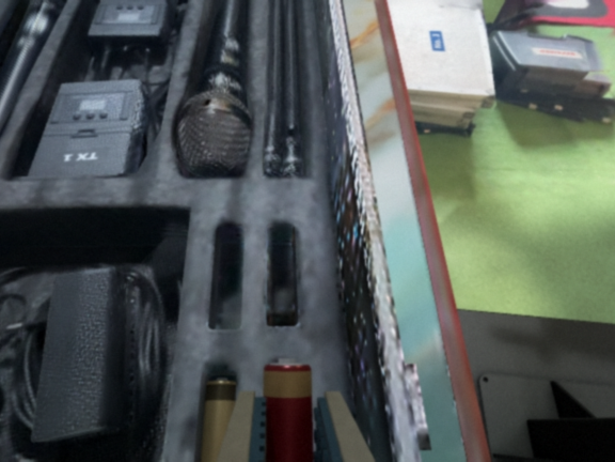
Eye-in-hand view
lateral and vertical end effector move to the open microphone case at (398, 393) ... right 32 mm; up 5 mm
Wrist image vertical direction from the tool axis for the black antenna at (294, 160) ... up
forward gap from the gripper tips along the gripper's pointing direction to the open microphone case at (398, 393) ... 12 mm
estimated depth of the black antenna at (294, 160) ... 215 mm
